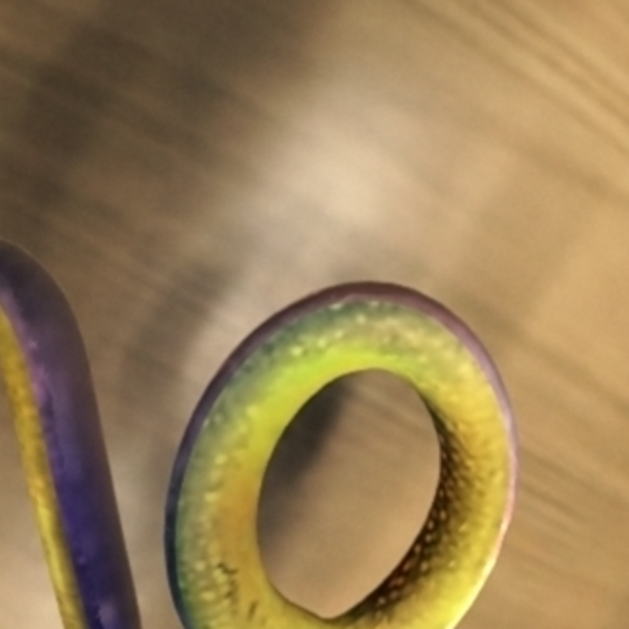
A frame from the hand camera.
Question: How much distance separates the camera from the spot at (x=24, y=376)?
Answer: The spot at (x=24, y=376) sits about 6.3 cm away.

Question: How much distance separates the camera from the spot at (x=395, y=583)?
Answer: The spot at (x=395, y=583) sits about 8.1 cm away.

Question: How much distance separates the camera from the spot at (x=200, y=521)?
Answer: The spot at (x=200, y=521) sits about 7.0 cm away.

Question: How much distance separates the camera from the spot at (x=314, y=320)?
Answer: The spot at (x=314, y=320) sits about 6.8 cm away.

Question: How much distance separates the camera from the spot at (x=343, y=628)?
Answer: The spot at (x=343, y=628) sits about 8.1 cm away.

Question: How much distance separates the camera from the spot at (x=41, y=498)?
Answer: The spot at (x=41, y=498) sits about 6.6 cm away.

